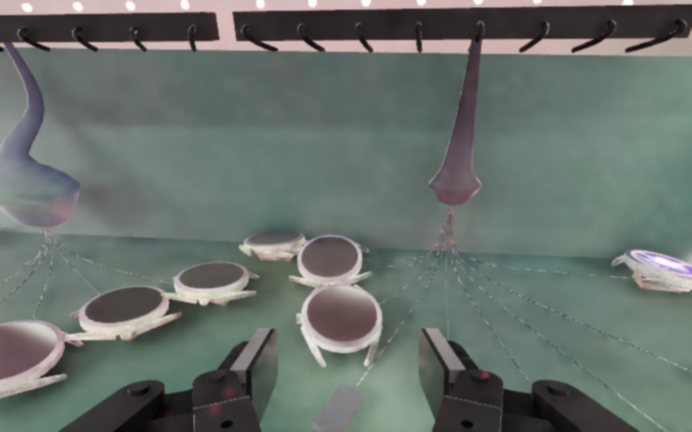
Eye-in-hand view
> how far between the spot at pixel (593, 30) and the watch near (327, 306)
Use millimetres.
approximately 211 mm
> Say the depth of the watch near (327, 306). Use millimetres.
approximately 214 mm
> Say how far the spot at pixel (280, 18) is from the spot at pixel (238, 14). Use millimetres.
approximately 25 mm
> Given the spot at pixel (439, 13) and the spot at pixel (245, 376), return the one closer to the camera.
the spot at pixel (245, 376)
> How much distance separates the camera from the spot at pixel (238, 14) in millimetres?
approximately 218 mm
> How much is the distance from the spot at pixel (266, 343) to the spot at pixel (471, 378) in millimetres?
approximately 68 mm
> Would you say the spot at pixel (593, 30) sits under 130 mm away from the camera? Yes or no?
no
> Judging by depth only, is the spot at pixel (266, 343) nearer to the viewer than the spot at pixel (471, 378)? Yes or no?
no
